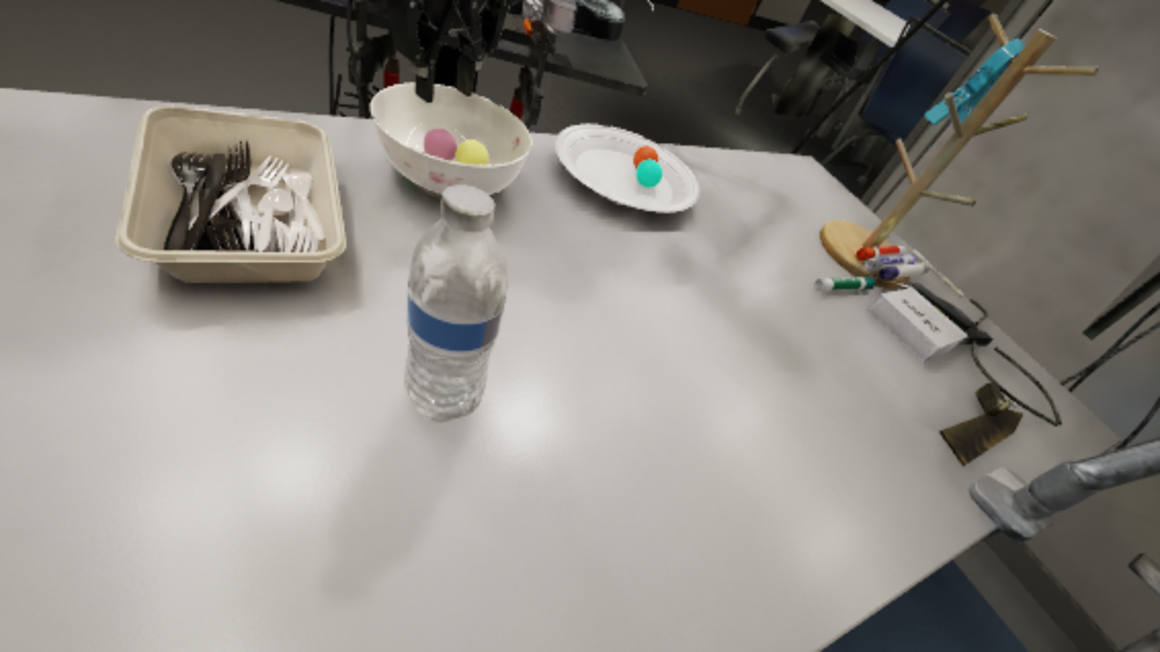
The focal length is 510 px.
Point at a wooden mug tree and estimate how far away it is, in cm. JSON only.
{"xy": [835, 234], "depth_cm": 87.1}
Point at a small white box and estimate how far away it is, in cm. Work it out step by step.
Position in the image: (898, 308)
Endpoints: (884, 293), (948, 351)
Size in the image = sqrt((948 - 884)^2 + (351 - 293)^2) = 86 px
True size: about 12.4 cm
Depth = focal length * true size / size in the image = 510 * 12.4 / 86 = 73.5 cm
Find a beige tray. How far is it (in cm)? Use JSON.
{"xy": [160, 136], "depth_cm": 48.0}
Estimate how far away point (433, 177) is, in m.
0.549
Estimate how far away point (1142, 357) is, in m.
1.139
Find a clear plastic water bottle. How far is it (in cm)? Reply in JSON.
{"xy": [435, 380], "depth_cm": 37.4}
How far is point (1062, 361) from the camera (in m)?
1.259
